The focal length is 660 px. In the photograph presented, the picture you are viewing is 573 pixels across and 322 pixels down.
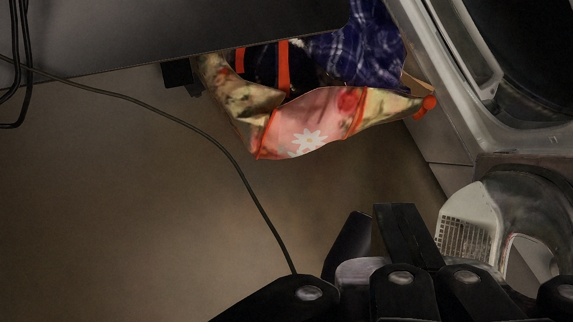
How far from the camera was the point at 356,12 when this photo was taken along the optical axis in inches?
57.09

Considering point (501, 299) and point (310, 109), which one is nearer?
point (501, 299)

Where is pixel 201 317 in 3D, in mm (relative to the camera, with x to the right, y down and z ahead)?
(-223, 411, 1727)

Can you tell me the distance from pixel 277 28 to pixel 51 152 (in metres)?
1.138

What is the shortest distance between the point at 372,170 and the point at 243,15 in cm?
120.8

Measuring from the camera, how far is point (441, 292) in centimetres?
12.4

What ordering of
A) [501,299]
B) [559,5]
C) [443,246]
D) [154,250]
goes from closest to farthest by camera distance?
[501,299] < [559,5] < [154,250] < [443,246]

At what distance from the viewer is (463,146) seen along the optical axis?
4.914 ft

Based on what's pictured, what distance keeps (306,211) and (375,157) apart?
24.4 centimetres

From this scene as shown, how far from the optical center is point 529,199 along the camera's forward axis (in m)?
1.207

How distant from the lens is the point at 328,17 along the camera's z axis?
0.670 meters

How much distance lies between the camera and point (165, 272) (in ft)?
5.588

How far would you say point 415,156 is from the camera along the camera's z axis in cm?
183.8

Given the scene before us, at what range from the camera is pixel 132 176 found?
1.677 meters

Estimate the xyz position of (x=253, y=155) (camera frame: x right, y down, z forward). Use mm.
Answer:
(-81, -14, 1593)

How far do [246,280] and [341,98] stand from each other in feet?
1.996

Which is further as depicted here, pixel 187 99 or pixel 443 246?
pixel 443 246

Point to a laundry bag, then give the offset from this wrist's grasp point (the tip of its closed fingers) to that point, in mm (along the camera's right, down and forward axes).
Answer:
[353,109], offset (118, -132, 1257)
